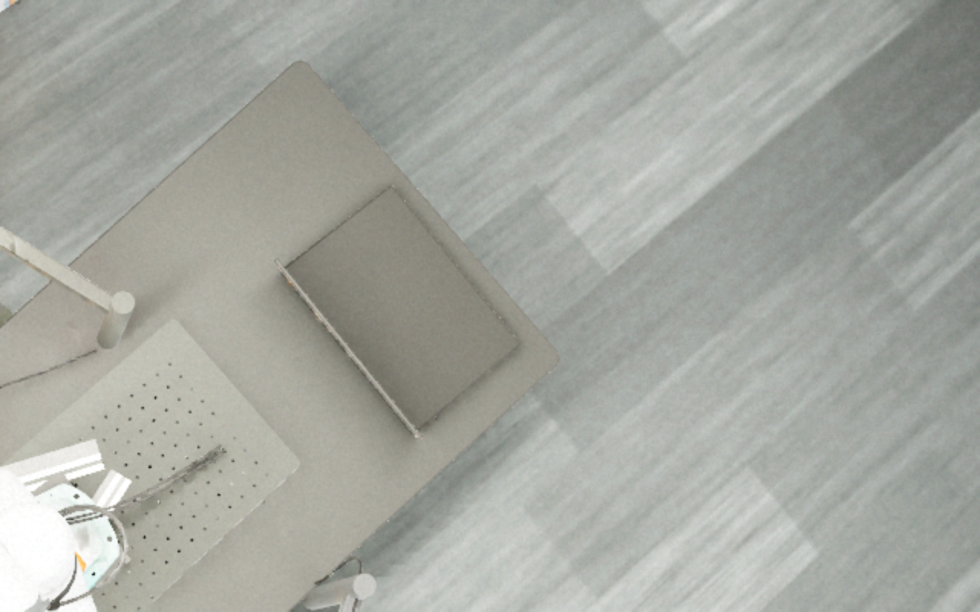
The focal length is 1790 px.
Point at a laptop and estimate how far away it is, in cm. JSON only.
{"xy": [409, 363], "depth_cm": 289.7}
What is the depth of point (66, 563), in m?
2.071
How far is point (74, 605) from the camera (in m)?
2.262
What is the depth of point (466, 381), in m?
2.917
